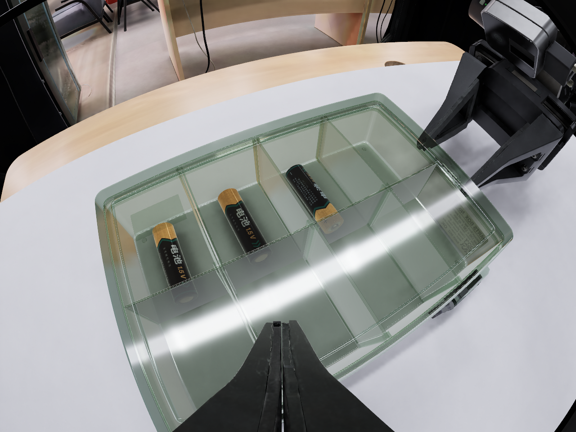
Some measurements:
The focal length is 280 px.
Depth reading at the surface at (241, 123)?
About 230mm.

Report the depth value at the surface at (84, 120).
About 268mm.

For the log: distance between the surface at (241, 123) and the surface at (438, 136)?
About 160mm.

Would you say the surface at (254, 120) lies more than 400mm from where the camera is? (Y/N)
N.

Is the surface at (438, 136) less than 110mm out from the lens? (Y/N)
N.

